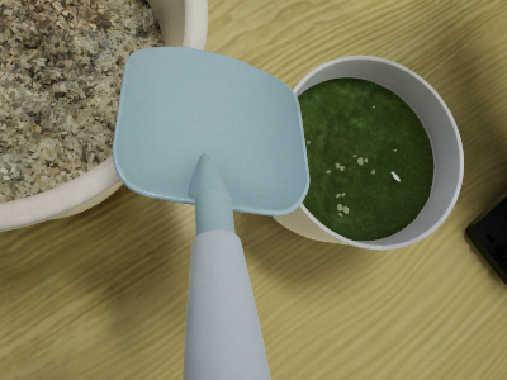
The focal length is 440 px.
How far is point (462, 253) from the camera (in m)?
0.413
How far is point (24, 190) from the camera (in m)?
0.247
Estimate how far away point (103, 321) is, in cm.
35.7
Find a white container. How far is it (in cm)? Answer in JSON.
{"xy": [372, 94], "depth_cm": 32.5}
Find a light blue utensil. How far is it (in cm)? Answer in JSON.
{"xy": [169, 115], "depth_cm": 17.6}
